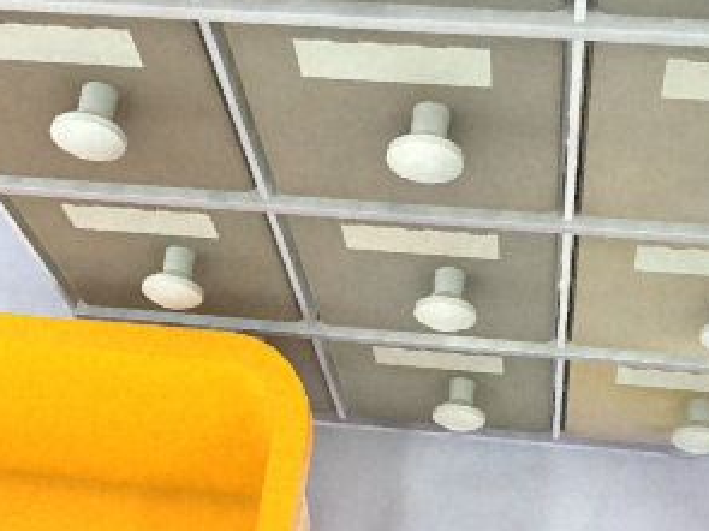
The scene depth at the orange plastic tub at pixel (x=159, y=522) is 0.472m.
Along the camera's viewing axis, the surface at (x=126, y=164) is 0.340m out.
Of the surface at (x=671, y=109) and the surface at (x=385, y=347), the more remote from the camera is the surface at (x=385, y=347).
The distance from the orange plastic tub at pixel (x=159, y=522) to the surface at (x=690, y=376) is 0.193m.
The surface at (x=690, y=376) has a depth from the camera of 0.406m.
